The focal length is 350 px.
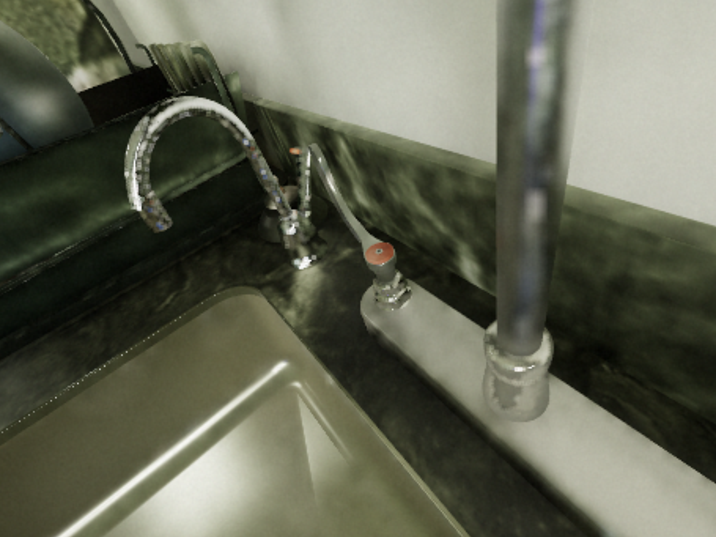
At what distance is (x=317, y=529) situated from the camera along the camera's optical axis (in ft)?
1.032

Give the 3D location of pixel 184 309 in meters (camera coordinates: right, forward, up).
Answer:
(-0.155, 0.346, -0.038)

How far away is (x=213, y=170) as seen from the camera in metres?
0.399

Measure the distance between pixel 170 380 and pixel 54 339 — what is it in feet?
0.378

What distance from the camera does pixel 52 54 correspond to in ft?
2.500

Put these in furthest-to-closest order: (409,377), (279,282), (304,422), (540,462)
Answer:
1. (304,422)
2. (279,282)
3. (409,377)
4. (540,462)

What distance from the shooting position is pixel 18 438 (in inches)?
12.36

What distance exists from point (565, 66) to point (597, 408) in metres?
0.161

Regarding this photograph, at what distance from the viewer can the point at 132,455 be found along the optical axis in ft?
1.233

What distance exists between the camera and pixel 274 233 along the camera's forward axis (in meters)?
0.379

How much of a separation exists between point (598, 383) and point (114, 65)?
1044mm

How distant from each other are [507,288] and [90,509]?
0.454m

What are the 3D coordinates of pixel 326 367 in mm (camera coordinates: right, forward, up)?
(-18, 252, -70)

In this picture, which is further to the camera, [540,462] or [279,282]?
[279,282]

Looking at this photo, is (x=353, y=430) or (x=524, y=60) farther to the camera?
(x=353, y=430)

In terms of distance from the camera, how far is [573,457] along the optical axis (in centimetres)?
14.8

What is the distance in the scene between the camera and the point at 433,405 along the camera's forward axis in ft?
0.685

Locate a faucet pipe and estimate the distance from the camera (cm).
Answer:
(548, 60), 6.6 cm
